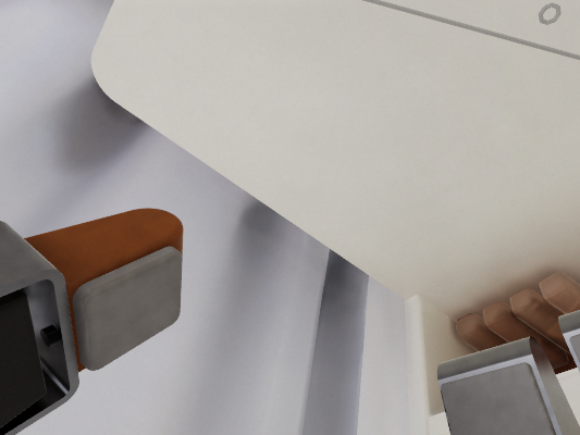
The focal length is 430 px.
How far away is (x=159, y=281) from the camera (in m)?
0.095

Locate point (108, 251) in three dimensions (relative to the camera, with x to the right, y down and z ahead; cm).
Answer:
(-3.8, 0.7, 9.0)

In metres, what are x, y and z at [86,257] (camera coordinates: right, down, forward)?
(-0.041, 0.008, 0.087)

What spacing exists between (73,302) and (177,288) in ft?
0.079

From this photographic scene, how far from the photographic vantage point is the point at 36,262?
7.6cm

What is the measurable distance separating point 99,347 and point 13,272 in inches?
0.99

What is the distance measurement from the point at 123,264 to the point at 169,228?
0.015 metres

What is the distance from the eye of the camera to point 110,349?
9.2cm

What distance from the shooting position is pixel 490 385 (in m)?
0.115

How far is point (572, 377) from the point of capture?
0.634ft

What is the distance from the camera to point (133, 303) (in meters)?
0.091

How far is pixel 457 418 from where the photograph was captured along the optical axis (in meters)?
0.117

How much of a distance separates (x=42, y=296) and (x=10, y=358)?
0.038 ft

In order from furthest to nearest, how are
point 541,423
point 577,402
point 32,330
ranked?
1. point 577,402
2. point 541,423
3. point 32,330

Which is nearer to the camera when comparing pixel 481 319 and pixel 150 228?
pixel 150 228

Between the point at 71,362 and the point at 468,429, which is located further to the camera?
the point at 468,429

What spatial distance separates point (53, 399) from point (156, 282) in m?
0.031

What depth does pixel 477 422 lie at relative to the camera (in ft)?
0.371

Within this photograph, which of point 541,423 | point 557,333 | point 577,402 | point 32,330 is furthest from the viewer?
point 557,333

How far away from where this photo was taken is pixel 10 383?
0.261 ft

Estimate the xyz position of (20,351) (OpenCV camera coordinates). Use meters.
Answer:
(-0.048, 0.024, 0.079)

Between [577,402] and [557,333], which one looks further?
[557,333]
